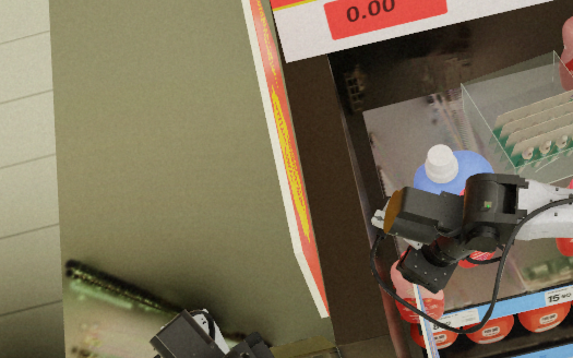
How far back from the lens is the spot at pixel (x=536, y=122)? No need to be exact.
approximately 1.6 m
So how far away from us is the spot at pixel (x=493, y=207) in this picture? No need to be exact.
approximately 1.2 m
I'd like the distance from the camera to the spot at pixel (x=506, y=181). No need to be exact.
approximately 1.2 m
